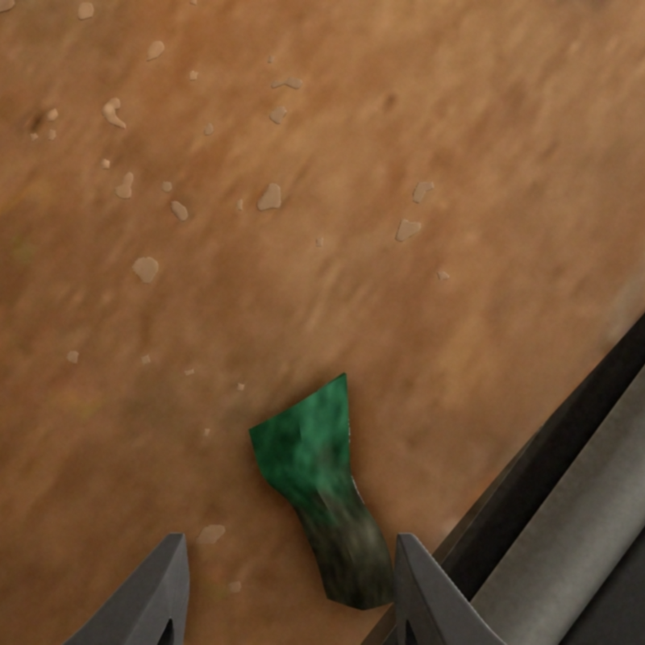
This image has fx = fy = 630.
Operator: In the wrist camera's image, what's the vertical gap between pixel (334,487) and the gripper's pointing direction (cm)?
Robot: 0.8 cm up
Operator: Going 40 cm along the direction the fingers point: short of pixel (643,383) still? True or false?
Robot: false
Operator: Pixel (334,487) — how far ahead of the fingertips along the approach axis (cm)?
Robot: ~1.1 cm
